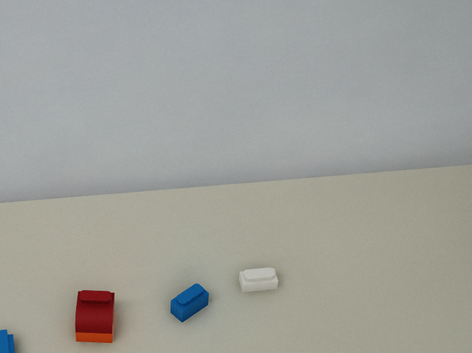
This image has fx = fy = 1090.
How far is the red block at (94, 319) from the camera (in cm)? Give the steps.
Real size ≈ 4.4 cm
Edges: (94, 342), (96, 290)
Size in pixels = √((96 - 94)² + (342 - 290)²) = 52 px
Depth = focal length × real size / size in pixels = 1090 × 4.4 / 52 = 92.2 cm
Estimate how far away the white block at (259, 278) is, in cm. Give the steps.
Real size ≈ 3.3 cm
Edges: (239, 281), (277, 277)
Size in pixels = √((277 - 239)² + (281 - 277)²) = 38 px
Depth = focal length × real size / size in pixels = 1090 × 3.3 / 38 = 94.7 cm
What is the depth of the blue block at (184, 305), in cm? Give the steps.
Real size ≈ 3.5 cm
Edges: (172, 314), (206, 290)
Size in pixels = √((206 - 172)² + (314 - 290)²) = 42 px
Depth = focal length × real size / size in pixels = 1090 × 3.5 / 42 = 90.8 cm
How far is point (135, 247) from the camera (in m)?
1.001
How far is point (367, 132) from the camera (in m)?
1.045
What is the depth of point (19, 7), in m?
0.902
